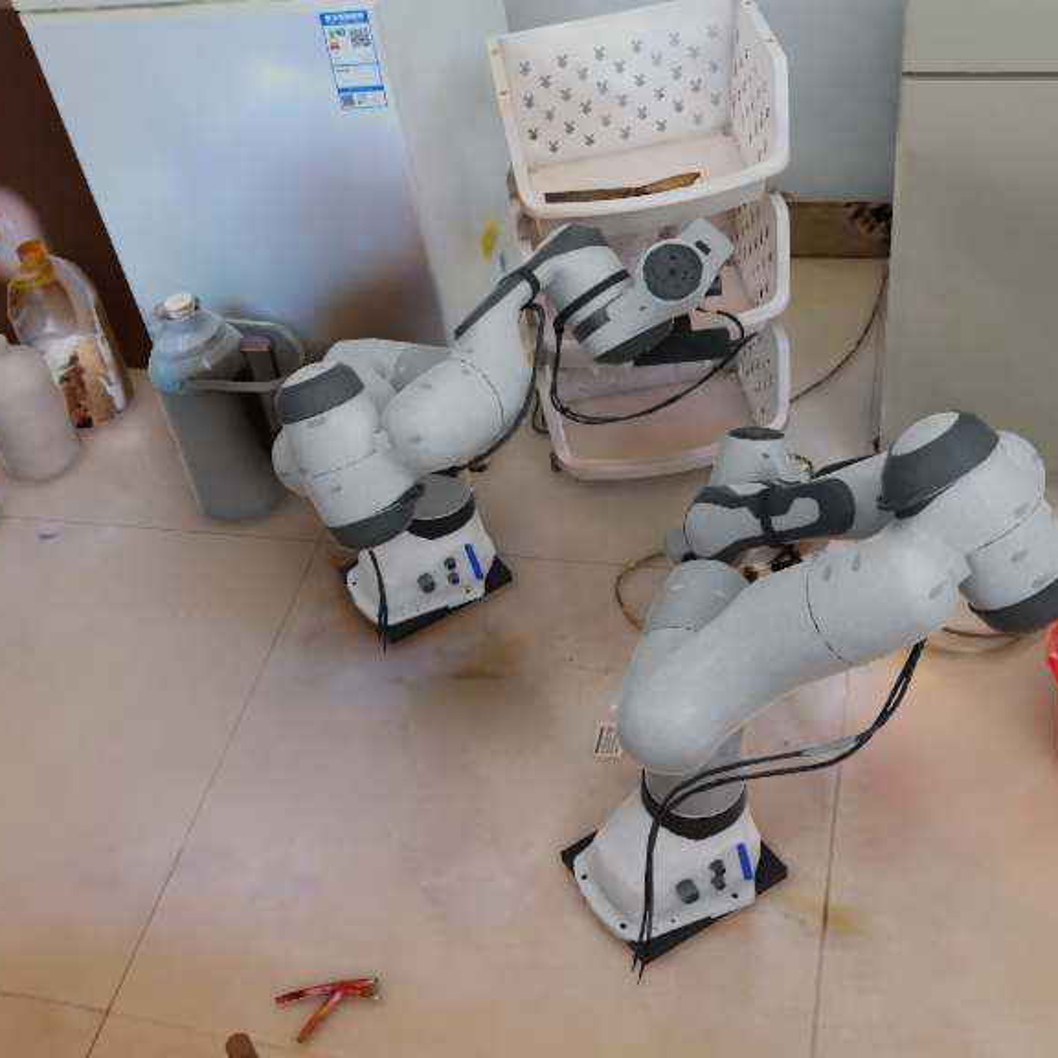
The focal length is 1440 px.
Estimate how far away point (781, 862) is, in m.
1.68
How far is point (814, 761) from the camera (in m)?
1.79
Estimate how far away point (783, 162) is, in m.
1.80
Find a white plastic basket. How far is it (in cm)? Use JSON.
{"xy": [682, 147], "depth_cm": 202.8}
